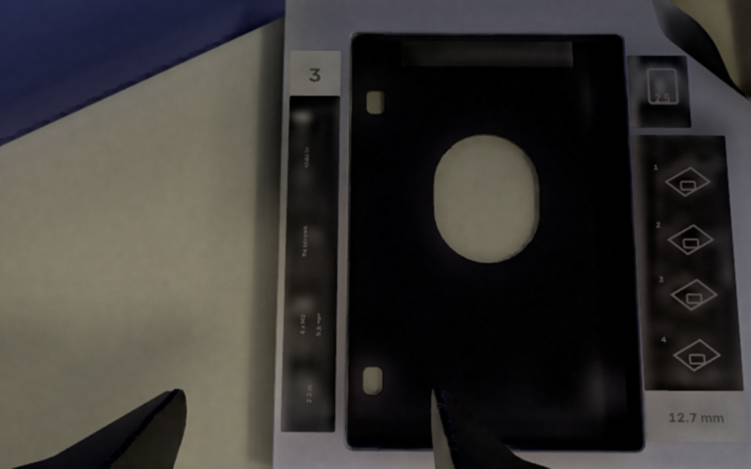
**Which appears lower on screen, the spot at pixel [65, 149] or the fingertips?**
the fingertips

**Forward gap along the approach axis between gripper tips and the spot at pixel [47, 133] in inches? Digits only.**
3.9

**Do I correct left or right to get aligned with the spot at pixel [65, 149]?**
left

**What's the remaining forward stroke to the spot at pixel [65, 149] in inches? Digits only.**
3.8

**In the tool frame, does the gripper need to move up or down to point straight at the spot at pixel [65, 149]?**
up

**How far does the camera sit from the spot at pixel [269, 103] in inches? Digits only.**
8.0

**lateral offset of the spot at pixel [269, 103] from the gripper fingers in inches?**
left: 0.8

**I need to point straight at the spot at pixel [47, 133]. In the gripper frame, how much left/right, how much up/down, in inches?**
left: 3.2, up: 1.2

